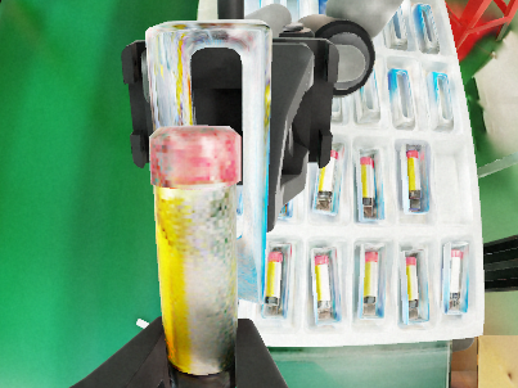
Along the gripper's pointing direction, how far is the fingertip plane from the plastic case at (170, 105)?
Looks like 29 millimeters.
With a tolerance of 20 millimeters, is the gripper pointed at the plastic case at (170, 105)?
No
